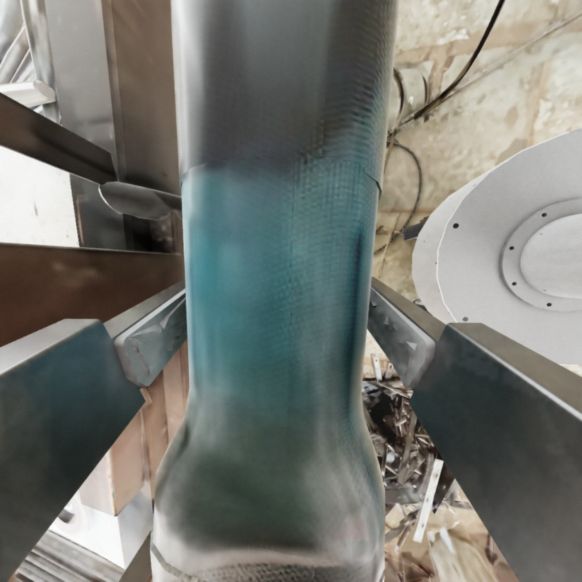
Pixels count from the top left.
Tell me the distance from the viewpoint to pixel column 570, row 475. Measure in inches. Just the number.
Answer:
0.7
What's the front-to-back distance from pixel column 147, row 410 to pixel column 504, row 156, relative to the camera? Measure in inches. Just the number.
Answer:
19.8
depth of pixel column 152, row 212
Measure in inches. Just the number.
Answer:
4.6
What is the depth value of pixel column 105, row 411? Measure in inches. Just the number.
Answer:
1.3
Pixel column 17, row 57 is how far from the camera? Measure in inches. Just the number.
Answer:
6.5
